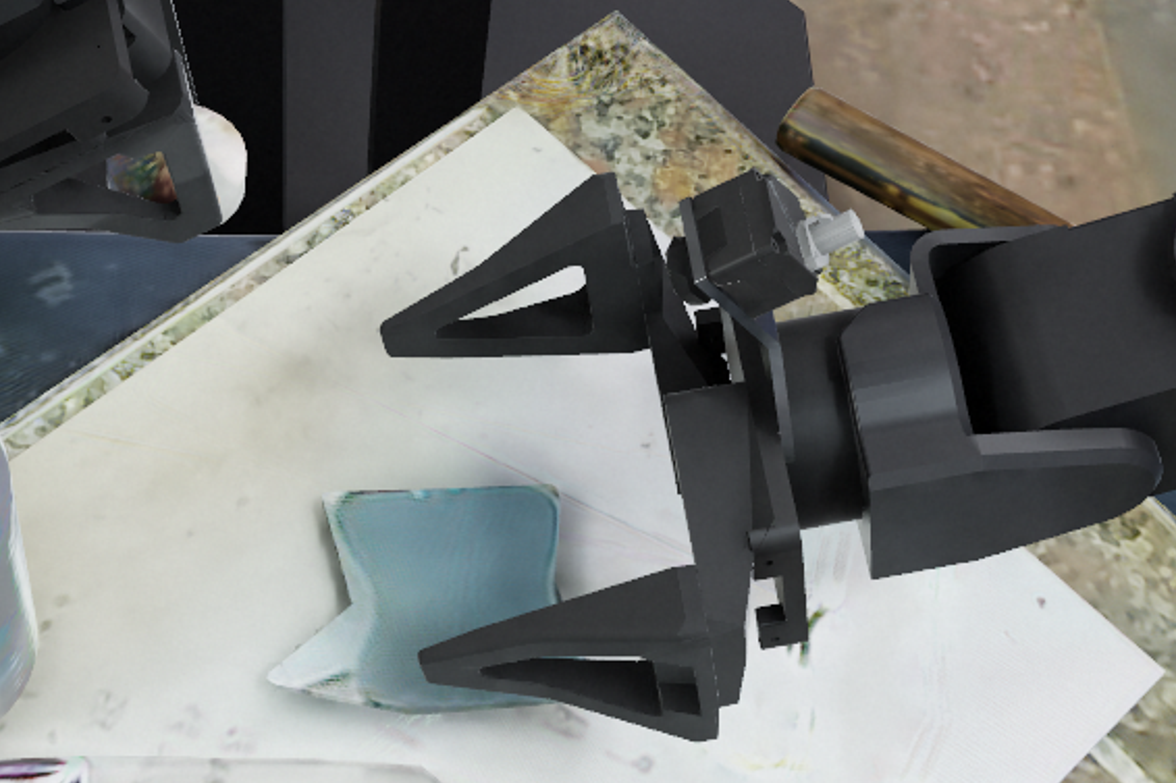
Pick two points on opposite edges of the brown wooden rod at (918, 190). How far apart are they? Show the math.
True span: about 2.7 cm
Opposite edges: (906, 215), (940, 151)
Span in the image = sqrt((940 - 906)^2 + (215 - 151)^2) = 72 px
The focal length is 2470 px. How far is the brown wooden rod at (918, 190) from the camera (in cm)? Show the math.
Depth = focal length * true span / span in the image = 2470 * 2.7 / 72 = 92.6 cm
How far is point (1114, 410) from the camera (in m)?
0.638
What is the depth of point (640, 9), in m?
1.569
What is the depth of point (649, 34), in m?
1.558
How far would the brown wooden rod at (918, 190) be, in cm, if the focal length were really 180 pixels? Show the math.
Depth = focal length * true span / span in the image = 180 * 2.7 / 72 = 6.8 cm
